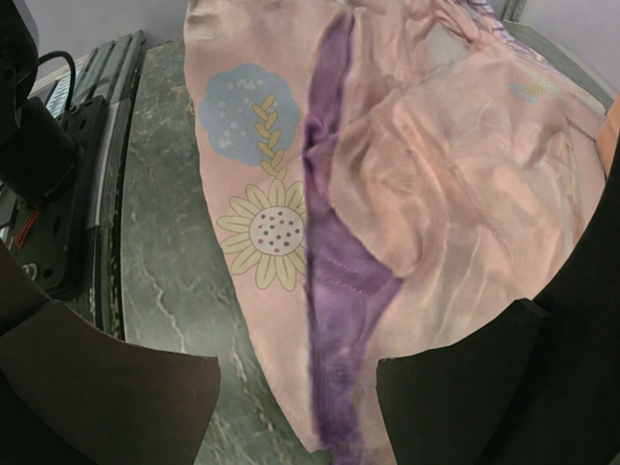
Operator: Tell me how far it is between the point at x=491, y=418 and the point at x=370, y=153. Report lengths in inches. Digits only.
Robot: 7.1
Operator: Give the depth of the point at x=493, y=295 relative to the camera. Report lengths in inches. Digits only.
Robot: 6.0
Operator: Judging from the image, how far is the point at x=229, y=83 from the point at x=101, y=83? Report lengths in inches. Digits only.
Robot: 9.5
